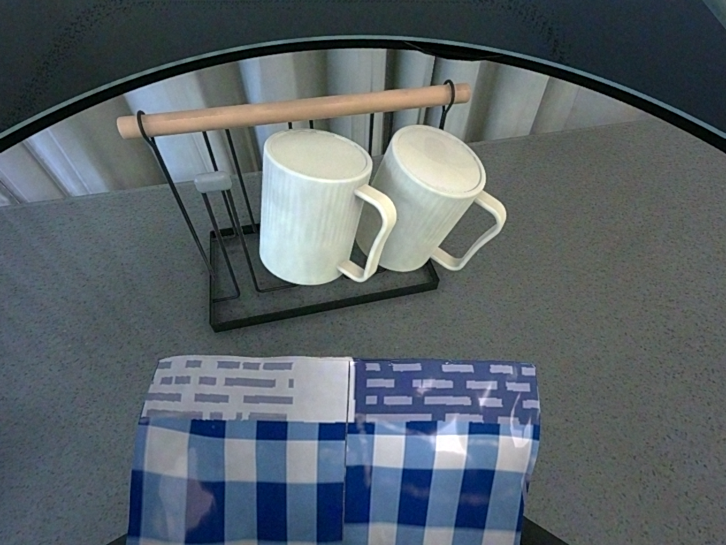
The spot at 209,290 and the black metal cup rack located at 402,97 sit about 0.25 m from each other.
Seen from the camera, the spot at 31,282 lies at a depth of 0.39 m.
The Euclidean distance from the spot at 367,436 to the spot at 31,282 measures 0.47 m.
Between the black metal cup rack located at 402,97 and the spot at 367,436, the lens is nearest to the spot at 367,436.
